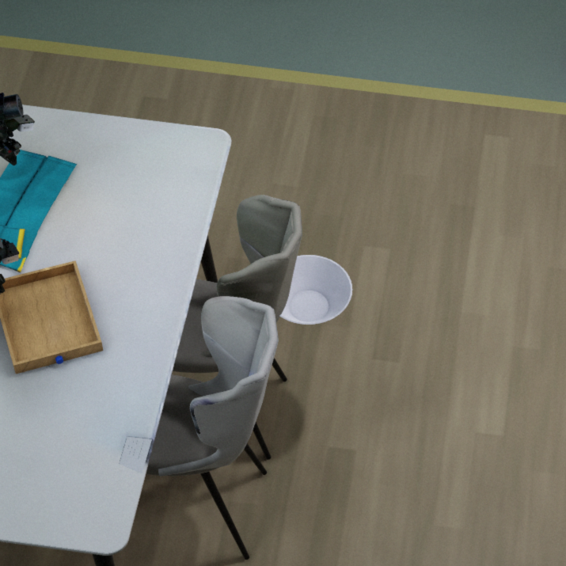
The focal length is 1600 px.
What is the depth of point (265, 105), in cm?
575.7
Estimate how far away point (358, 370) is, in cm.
507.7
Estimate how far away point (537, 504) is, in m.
4.813
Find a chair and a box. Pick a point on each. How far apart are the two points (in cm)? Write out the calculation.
Chair: at (228, 406), depth ≈ 402.1 cm
Box: at (62, 332), depth ≈ 419.2 cm
Difference across the image ≈ 48.7 cm
Depth difference = 419.2 − 402.1 = 17.1 cm
Total distance = √(difference across the image² + depth difference²) = √(48.7² + 17.1²) = 51.6 cm
